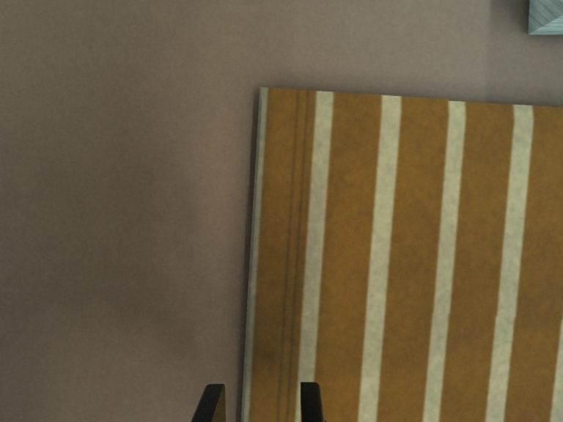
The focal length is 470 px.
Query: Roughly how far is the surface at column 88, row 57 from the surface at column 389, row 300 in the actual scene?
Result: approximately 15.5cm
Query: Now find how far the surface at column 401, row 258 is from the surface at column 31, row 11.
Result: approximately 17.7cm
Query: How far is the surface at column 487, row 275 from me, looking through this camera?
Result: approximately 18.9cm
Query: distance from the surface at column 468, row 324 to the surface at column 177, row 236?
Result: approximately 12.3cm
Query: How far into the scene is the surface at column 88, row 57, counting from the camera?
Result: approximately 19.1cm
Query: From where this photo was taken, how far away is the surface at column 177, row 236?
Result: approximately 19.7cm
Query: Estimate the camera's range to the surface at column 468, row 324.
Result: approximately 19.0cm
